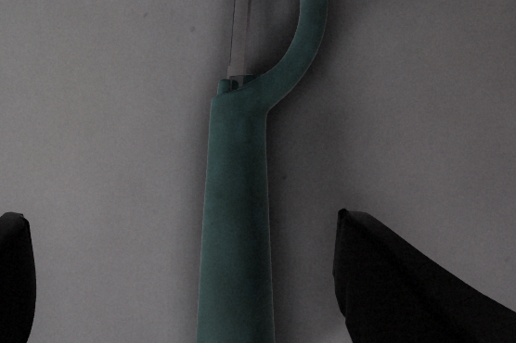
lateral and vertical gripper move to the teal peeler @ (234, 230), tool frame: right: 0.5 in / down: 0.5 in
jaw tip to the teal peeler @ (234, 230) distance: 1.2 in
